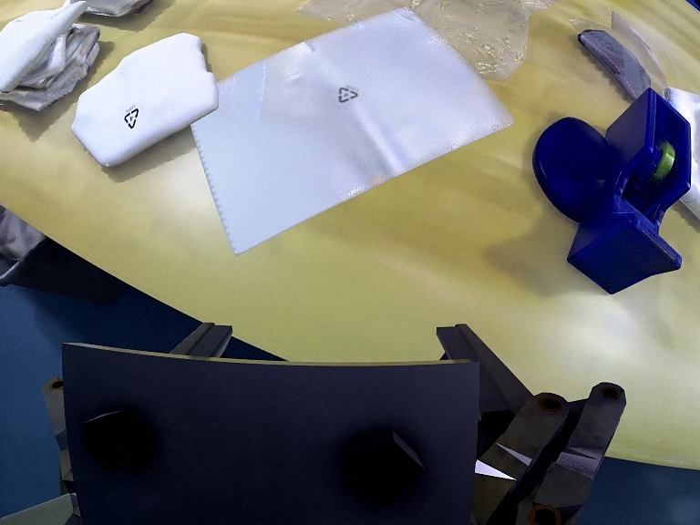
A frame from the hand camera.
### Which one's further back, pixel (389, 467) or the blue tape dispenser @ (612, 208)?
The blue tape dispenser @ (612, 208)

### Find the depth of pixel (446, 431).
1.8 centimeters

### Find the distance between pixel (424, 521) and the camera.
1.7 centimeters

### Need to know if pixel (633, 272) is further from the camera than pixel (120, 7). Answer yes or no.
No

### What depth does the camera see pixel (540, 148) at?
31.4 centimeters

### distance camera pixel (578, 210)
29.4 centimeters

